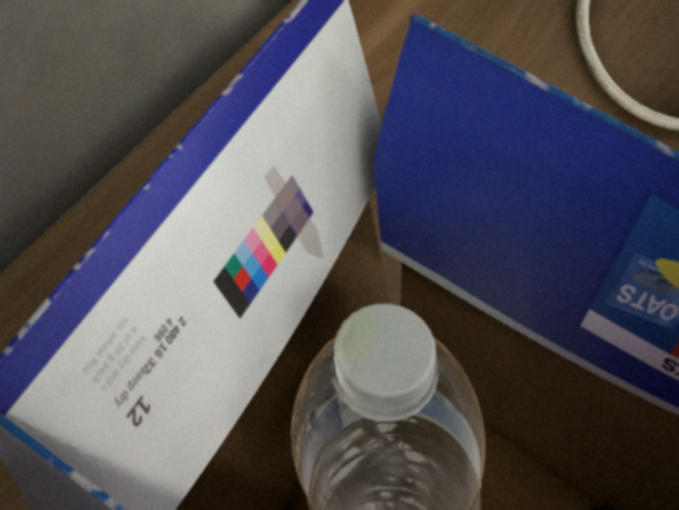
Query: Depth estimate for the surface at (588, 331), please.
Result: 390 millimeters
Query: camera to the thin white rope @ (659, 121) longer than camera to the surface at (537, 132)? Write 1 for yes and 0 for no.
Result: 1
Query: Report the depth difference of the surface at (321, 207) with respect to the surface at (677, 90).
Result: -261 millimeters
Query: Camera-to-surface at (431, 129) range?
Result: 383 millimeters
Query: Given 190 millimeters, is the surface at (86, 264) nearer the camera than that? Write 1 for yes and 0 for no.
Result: 0
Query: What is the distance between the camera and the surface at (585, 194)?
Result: 367 millimeters
